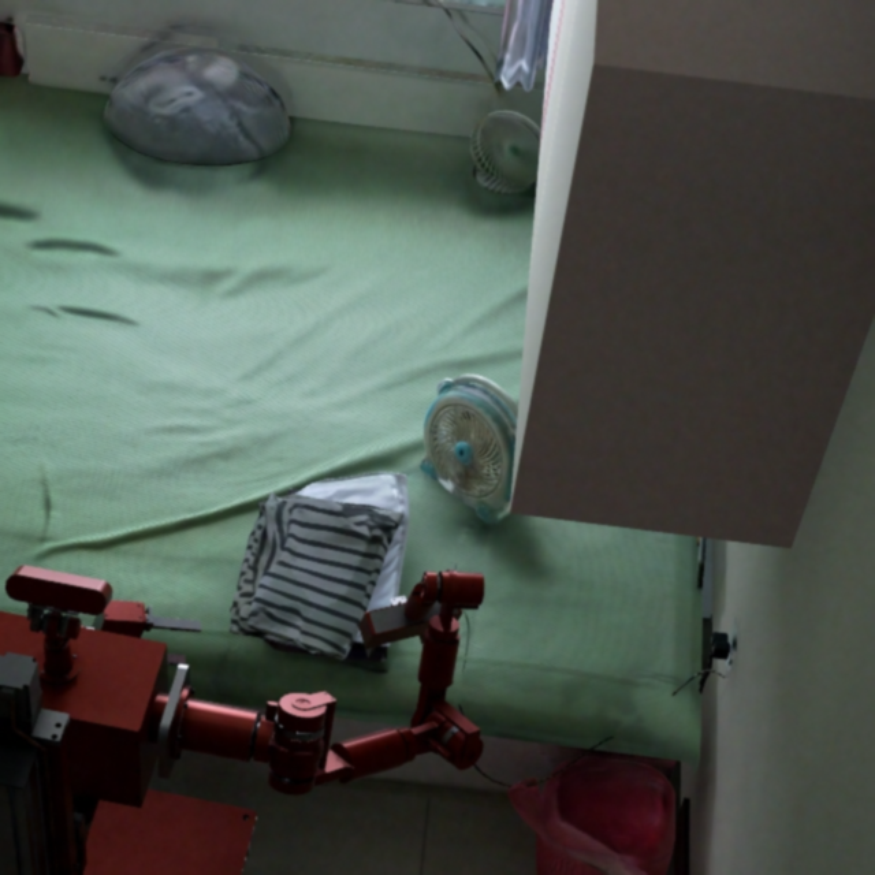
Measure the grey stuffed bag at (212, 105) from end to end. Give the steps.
Physical span ≈ 40.5 cm
Endpoints: (106, 105), (284, 105)
Apparent span = 284 - 106 = 178 px
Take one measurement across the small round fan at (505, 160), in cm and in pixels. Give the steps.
Physical span ≈ 19.4 cm
Endpoints: (505, 111), (505, 195)
Apparent span = 195 - 111 = 84 px
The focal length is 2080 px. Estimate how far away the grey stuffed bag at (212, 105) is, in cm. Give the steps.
Distance from the camera = focal length × physical span / apparent span = 2080 × 40.5 / 178 = 473.3 cm
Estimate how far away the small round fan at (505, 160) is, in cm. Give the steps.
Distance from the camera = focal length × physical span / apparent span = 2080 × 19.4 / 84 = 480.4 cm
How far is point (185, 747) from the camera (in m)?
3.25
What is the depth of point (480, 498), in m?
4.09
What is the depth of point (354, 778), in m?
3.35
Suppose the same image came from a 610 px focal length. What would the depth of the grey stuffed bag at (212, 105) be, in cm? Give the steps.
Distance from the camera = focal length × physical span / apparent span = 610 × 40.5 / 178 = 138.8 cm
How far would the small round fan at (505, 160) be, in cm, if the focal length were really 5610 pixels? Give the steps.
Distance from the camera = focal length × physical span / apparent span = 5610 × 19.4 / 84 = 1295.6 cm
